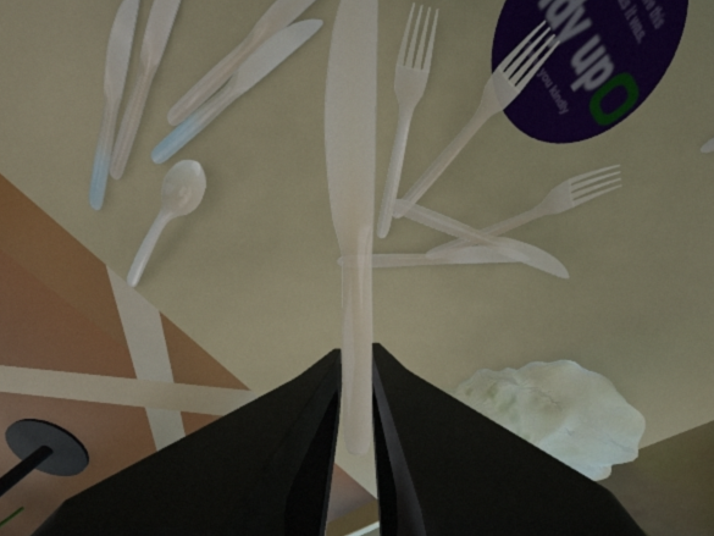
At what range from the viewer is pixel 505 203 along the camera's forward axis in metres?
0.206

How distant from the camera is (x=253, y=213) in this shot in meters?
0.228

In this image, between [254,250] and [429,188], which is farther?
[254,250]

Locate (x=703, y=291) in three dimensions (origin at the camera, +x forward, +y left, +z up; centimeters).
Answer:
(21.3, -30.7, -2.2)

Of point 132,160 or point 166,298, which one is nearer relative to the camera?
point 132,160

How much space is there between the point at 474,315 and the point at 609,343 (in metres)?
0.136

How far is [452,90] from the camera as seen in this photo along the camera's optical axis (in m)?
0.187

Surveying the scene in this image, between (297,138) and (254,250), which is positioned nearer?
(297,138)

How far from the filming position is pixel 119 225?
243mm

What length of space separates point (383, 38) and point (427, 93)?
4.6cm

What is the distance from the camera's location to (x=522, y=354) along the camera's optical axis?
24.8 cm

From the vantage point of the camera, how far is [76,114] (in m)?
0.217

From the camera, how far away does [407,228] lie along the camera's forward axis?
22.0 centimetres

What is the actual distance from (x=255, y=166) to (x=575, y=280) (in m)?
0.292

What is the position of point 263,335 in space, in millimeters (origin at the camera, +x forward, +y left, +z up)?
(267, 96, -71)

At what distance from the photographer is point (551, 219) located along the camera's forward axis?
20.7cm

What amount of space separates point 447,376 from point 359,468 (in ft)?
0.580
